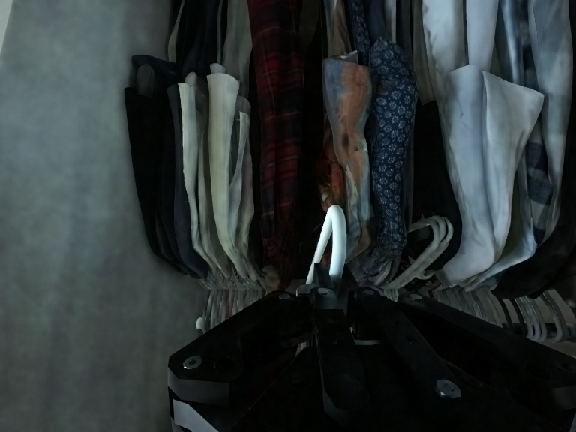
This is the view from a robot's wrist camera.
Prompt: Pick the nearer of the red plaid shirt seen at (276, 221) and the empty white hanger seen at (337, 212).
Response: The empty white hanger

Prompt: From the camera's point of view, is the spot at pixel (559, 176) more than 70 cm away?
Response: No

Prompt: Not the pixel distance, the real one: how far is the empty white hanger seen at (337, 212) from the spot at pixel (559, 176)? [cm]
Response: 41.6 cm

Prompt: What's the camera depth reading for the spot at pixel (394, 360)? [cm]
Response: 8.1 cm

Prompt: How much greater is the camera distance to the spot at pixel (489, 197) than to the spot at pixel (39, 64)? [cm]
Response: 10.5 cm

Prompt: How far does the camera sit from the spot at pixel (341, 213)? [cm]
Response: 14.2 cm

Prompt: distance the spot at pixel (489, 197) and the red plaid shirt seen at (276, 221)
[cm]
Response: 31.7 cm

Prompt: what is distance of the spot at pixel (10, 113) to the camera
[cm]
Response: 23.8 cm

